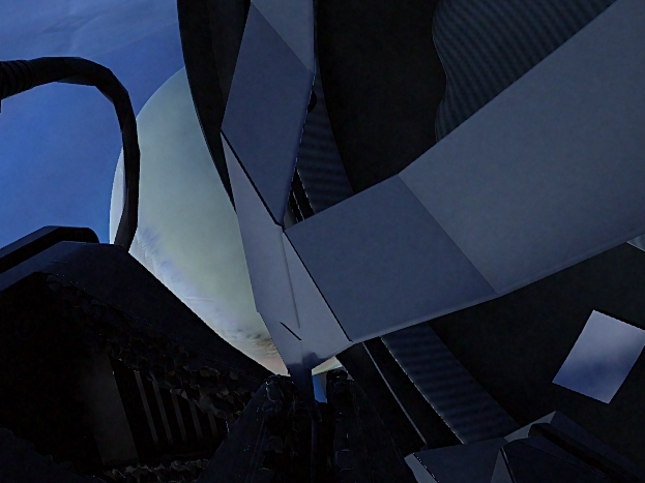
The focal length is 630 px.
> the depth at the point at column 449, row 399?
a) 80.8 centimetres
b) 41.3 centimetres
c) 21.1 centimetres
c)
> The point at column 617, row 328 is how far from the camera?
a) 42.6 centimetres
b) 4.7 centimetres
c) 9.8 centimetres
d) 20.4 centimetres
d)
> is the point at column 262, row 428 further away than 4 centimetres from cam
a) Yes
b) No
a)
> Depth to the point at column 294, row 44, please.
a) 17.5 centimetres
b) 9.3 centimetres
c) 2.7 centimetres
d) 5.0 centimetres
b)
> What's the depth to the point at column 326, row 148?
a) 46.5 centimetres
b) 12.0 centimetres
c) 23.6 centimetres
c)
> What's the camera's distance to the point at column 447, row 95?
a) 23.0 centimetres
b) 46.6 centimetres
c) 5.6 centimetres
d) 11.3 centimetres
a)
